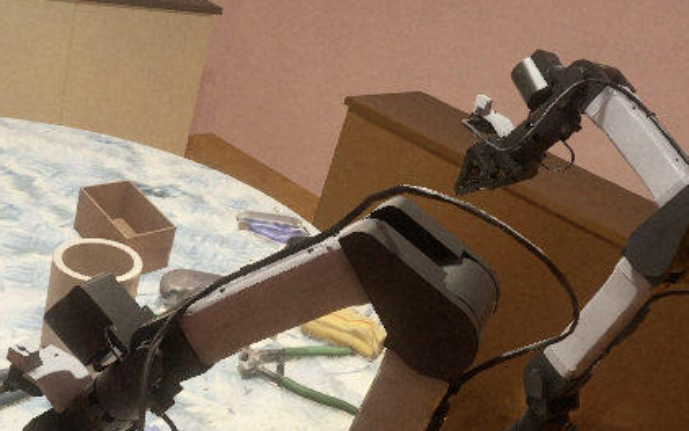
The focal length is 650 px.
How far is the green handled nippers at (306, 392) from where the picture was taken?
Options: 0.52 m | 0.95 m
0.95 m
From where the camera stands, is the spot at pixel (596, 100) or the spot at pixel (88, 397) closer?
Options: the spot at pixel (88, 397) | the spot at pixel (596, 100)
the spot at pixel (88, 397)
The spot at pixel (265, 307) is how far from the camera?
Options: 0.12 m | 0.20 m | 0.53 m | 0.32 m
0.53 m
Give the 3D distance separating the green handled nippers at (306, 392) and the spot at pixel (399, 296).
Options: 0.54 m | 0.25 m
0.54 m
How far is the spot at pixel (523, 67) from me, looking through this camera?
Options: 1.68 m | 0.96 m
0.96 m
